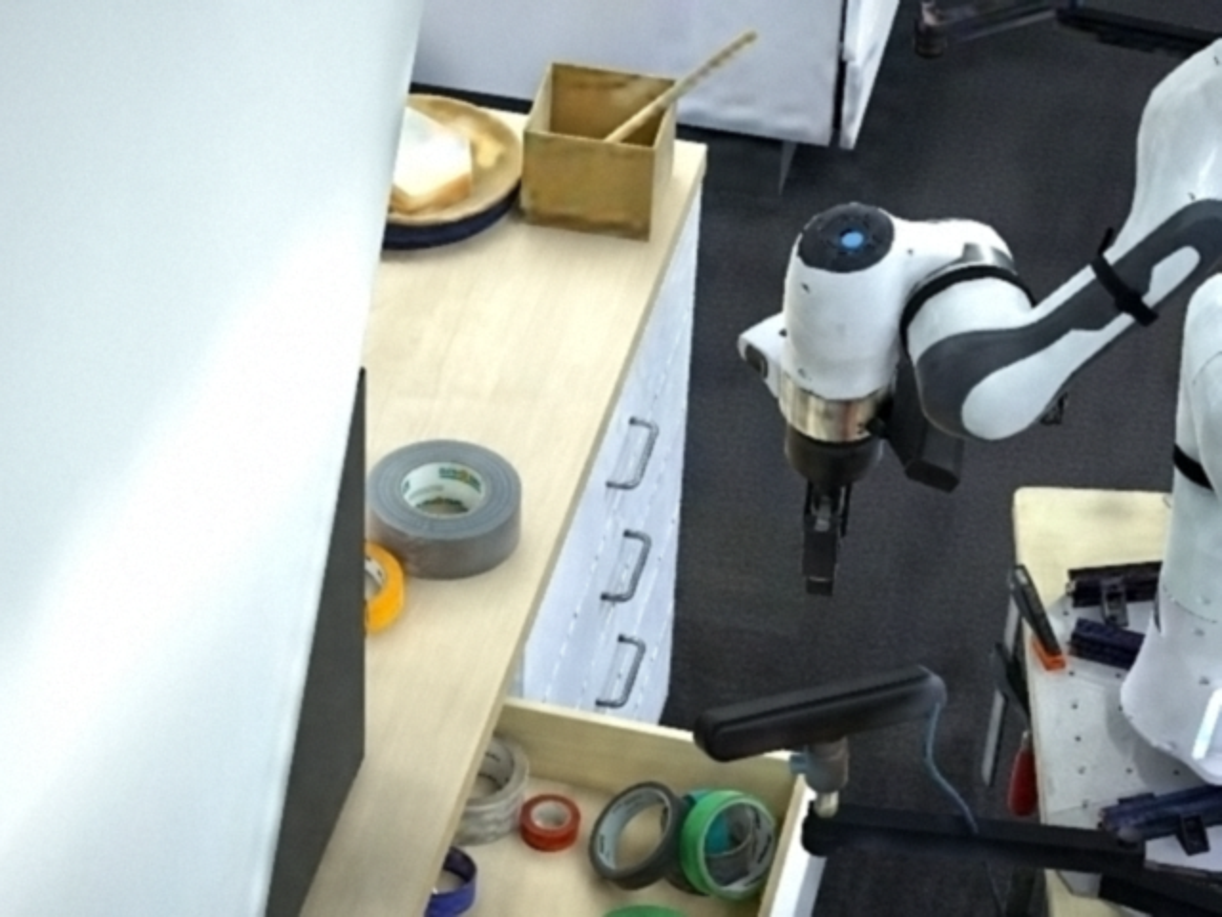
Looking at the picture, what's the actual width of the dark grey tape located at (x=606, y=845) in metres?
Somewhere near 0.10 m.
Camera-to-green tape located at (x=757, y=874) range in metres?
Roughly 3.23 m from the viewpoint.
